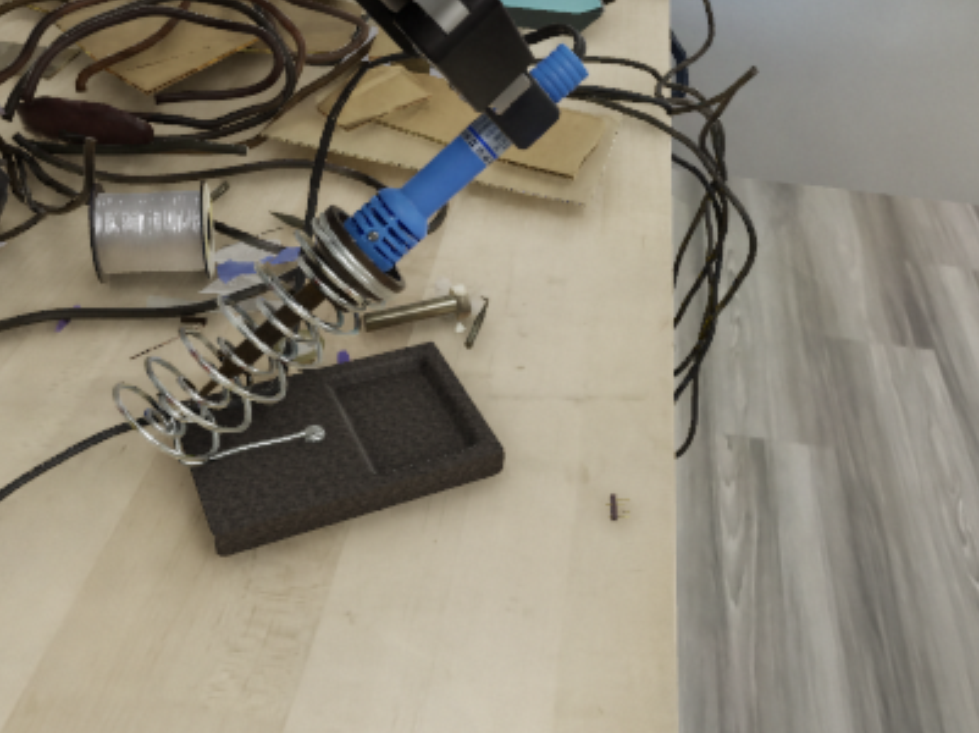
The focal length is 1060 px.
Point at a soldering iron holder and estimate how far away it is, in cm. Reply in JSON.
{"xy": [374, 409], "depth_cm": 48.3}
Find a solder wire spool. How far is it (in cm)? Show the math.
Position in the image: (125, 233)
Edges: (90, 233), (211, 230)
Apparent span = √((211 − 90)² + (233 − 230)²) = 121 px
Actual span ≈ 5.8 cm
Distance = focal length × actual span ÷ apparent span = 1060 × 5.8 ÷ 121 = 50.8 cm
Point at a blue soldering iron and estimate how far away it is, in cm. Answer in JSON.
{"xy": [401, 221], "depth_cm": 40.3}
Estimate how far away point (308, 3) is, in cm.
79.2
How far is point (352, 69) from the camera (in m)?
0.749
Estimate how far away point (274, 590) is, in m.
0.411
